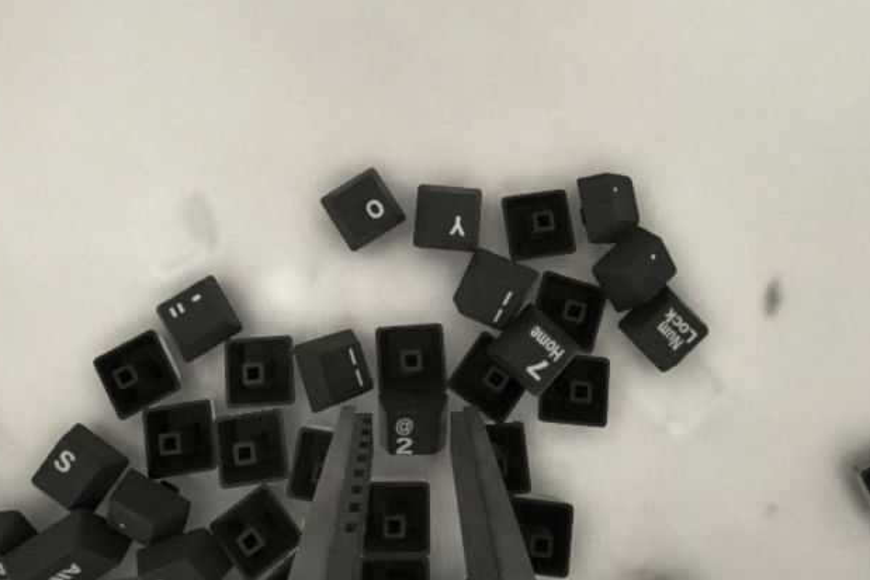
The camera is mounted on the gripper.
Does the loose black keycap at (x=539, y=337) measure less than 0.007 metres from side to side?
Answer: no
How much jaw opening does the black keycap at (x=412, y=412) require, in metres? Leave out the unit.
Answer: 0.018
